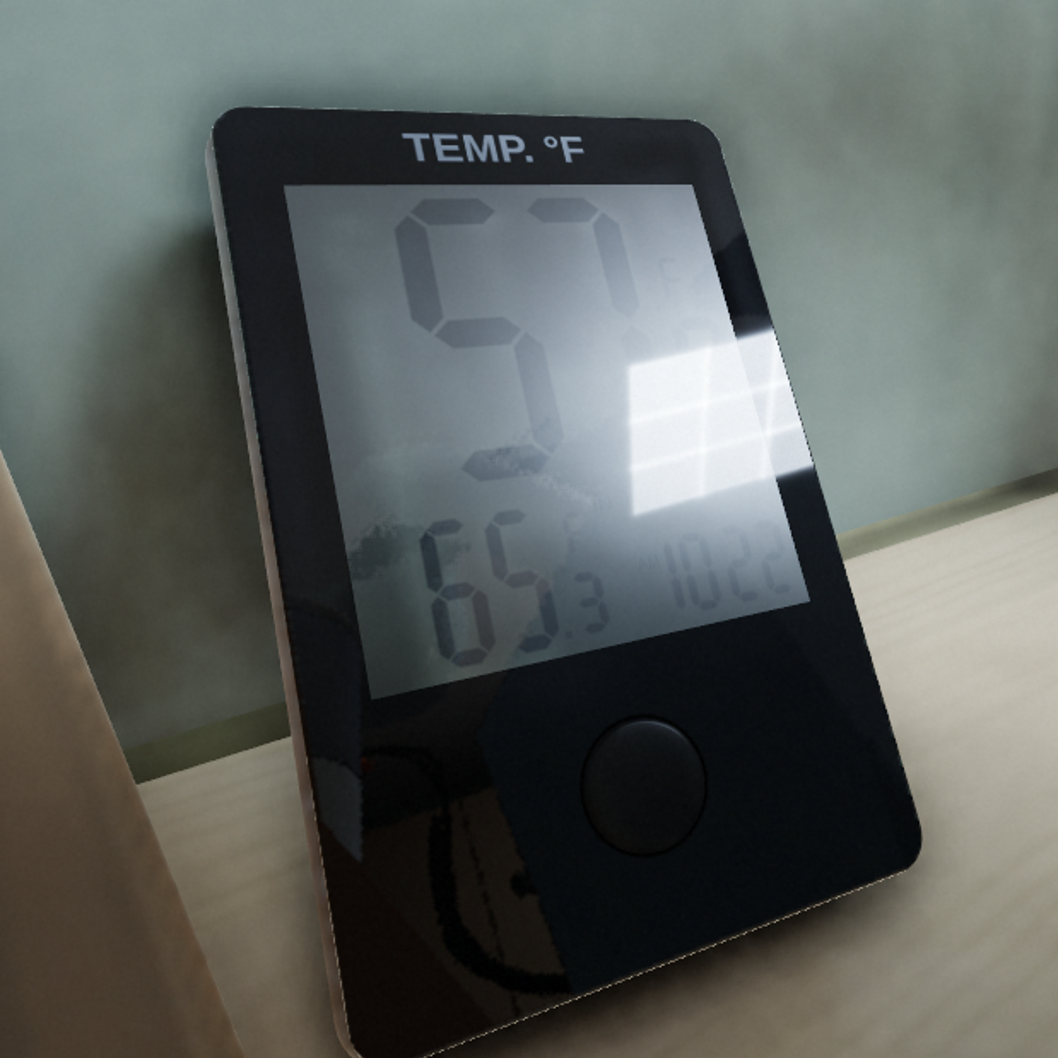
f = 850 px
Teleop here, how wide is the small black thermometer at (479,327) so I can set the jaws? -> Approx. 5.8 centimetres.
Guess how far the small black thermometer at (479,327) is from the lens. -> Approx. 8.9 centimetres.
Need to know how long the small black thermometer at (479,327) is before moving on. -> Approx. 9.0 centimetres.
